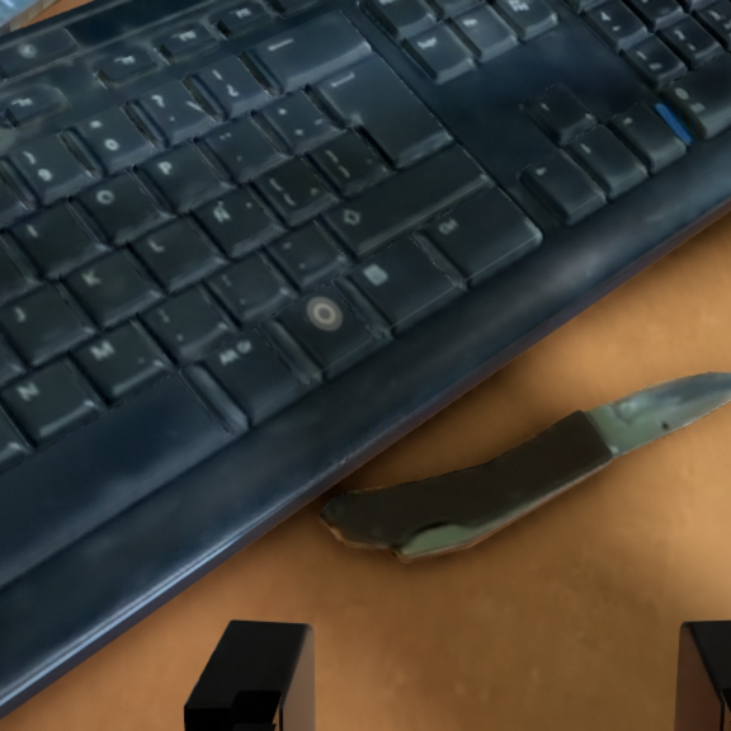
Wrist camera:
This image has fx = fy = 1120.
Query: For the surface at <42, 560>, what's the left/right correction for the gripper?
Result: Left: 96 mm
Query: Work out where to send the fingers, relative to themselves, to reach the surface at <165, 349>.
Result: Left: 78 mm / up: 1 mm / forward: 164 mm
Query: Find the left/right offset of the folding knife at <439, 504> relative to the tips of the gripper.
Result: Left: 11 mm
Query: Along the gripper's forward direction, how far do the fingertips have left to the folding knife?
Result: About 162 mm
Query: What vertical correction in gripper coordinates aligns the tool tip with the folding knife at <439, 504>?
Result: Down: 38 mm
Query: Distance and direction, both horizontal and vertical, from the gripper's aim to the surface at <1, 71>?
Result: Left: 129 mm / up: 69 mm
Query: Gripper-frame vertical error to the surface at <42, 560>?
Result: Down: 37 mm
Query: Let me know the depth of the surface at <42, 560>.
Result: About 244 mm
